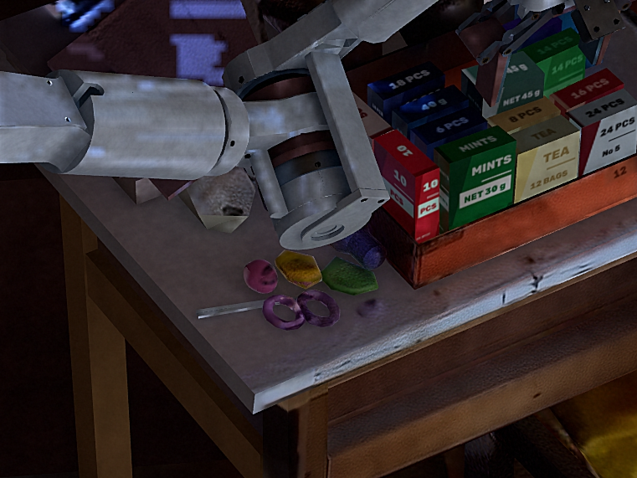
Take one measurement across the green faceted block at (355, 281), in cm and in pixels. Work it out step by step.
Actual size ≈ 4.1 cm
Opposite edges: (324, 268), (374, 289)
Size in pixels = √((374 - 324)² + (289 - 268)²) = 54 px
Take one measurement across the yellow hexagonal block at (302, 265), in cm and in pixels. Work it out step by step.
Actual size ≈ 2.6 cm
Opposite edges: (286, 278), (313, 257)
Size in pixels = √((313 - 286)² + (278 - 257)²) = 34 px
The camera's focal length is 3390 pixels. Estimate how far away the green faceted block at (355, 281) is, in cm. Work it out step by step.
Distance = focal length × actual size / size in pixels = 3390 × 4.1 / 54 = 257.4 cm
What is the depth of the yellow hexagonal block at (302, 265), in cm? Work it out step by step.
Distance = focal length × actual size / size in pixels = 3390 × 2.6 / 34 = 259.2 cm
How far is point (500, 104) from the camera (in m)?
2.500
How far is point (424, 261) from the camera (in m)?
2.471
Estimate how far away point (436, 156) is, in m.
2.455
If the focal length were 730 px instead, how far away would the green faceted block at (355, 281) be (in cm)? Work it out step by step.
Distance = focal length × actual size / size in pixels = 730 × 4.1 / 54 = 55.4 cm
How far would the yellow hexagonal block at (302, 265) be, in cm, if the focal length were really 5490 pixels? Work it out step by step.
Distance = focal length × actual size / size in pixels = 5490 × 2.6 / 34 = 419.8 cm
